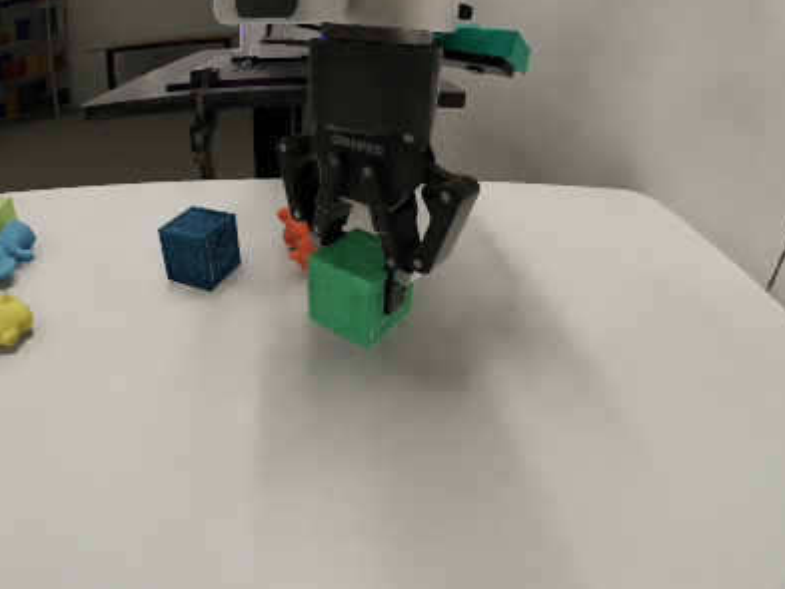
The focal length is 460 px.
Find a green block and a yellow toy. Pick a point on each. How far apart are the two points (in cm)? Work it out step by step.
Green block: at (334, 294), depth ≈ 30.0 cm
Yellow toy: at (4, 324), depth ≈ 28.5 cm
Gap in the image plane ≈ 28.6 cm
Depth gap = 30.0 − 28.5 = 1.5 cm
Distance = √(gap in the image plane² + depth gap²) = √(28.6² + 1.5²) = 28.6 cm
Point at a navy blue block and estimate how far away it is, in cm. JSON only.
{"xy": [198, 236], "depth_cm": 36.8}
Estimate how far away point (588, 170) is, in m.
0.920
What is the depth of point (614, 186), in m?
0.829
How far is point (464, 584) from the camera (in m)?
0.196
